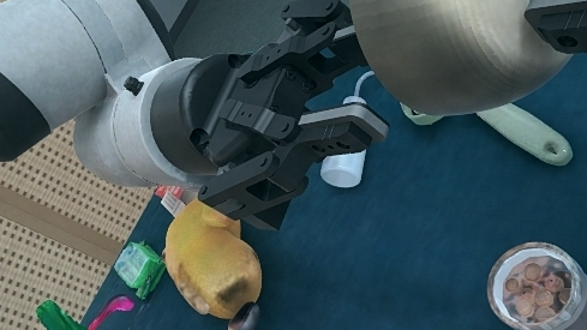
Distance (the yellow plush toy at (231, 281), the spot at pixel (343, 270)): 131 mm
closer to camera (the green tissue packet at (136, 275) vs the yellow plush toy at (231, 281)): the yellow plush toy
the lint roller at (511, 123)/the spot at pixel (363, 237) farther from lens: the spot at pixel (363, 237)
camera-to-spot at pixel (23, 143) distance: 372 mm
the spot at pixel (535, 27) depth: 205 mm
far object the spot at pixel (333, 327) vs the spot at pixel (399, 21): the spot at pixel (333, 327)
